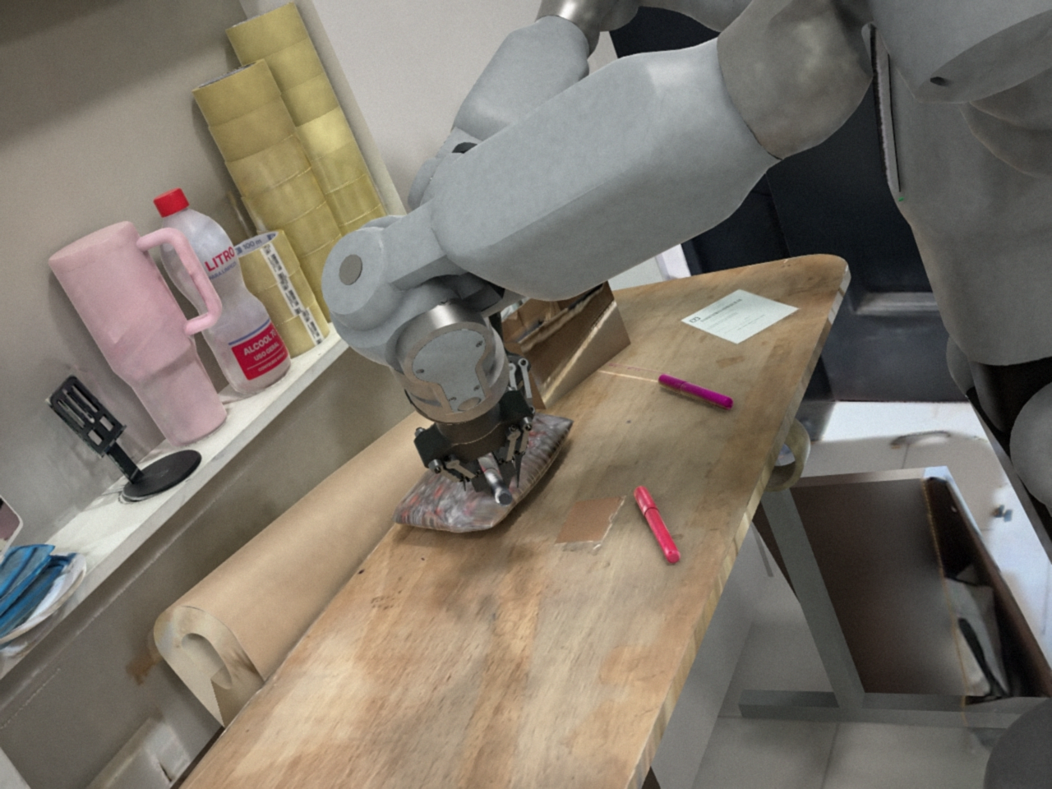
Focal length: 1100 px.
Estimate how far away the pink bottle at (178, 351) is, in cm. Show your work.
Actual span ≈ 22.2 cm
Edges: (117, 250), (222, 424)
Span in the image = √((222 − 117)² + (424 − 250)²) = 203 px
Distance = focal length × actual span / span in the image = 1100 × 22.2 / 203 = 120.3 cm
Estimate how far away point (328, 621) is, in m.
1.19
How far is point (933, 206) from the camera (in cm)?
97.7
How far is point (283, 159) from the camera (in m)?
1.35
